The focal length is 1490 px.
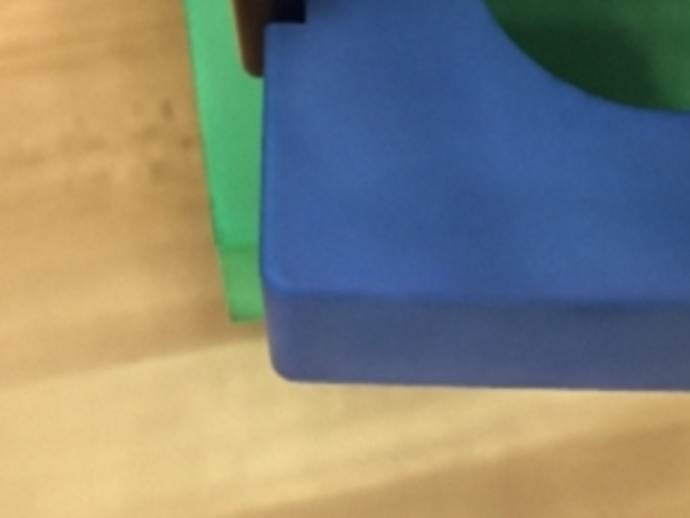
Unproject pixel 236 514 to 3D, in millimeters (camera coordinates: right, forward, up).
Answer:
(-17, 227, -39)

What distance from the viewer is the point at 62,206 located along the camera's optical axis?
9.57 inches

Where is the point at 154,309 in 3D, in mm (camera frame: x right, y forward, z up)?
(-31, 237, -8)

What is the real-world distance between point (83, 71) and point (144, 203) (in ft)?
0.087

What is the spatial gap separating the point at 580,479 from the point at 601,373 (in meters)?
0.072

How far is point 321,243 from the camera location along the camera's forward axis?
0.440 feet

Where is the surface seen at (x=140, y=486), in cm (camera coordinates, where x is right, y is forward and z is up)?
(-3.1, 22.8, -3.5)

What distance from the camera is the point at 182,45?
0.252 m

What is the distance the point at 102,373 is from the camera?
0.234m

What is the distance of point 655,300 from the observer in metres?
0.134

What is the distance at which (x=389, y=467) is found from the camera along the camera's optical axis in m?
0.229

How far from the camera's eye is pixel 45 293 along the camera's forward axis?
238mm

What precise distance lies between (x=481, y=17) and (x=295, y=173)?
2.4cm

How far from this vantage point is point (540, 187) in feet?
0.447

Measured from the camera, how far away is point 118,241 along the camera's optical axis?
0.791 feet
